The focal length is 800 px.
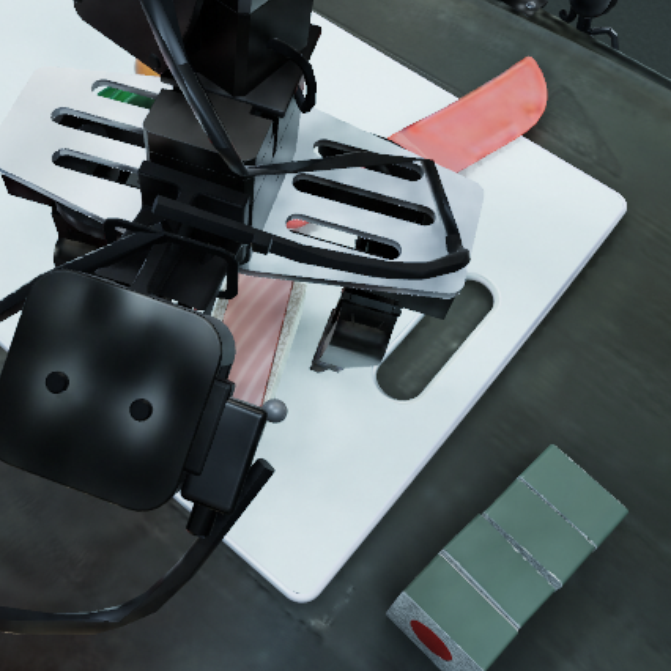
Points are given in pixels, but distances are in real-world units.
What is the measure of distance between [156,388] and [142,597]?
5.2cm

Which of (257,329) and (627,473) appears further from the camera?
(627,473)

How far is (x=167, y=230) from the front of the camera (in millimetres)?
185

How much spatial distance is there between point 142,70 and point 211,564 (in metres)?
0.248

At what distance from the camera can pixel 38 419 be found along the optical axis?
0.177 meters

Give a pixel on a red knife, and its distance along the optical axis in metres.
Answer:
(452, 145), 0.438 metres

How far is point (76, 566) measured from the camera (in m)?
0.312

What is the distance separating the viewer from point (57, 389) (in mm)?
175

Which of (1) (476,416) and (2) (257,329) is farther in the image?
(1) (476,416)

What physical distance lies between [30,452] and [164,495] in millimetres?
32

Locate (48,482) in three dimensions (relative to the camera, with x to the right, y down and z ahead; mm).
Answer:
(-121, 62, 327)

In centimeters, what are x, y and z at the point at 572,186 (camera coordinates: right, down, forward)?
(12.5, -7.9, 43.9)

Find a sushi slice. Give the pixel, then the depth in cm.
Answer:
[582,495], 31.6 cm

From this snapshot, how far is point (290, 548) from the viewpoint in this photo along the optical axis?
322 mm

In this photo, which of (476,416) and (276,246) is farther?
(476,416)

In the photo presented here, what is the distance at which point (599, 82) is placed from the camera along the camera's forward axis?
0.494m

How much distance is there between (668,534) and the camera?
353 millimetres

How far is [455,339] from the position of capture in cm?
38.9

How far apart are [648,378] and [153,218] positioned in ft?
0.898
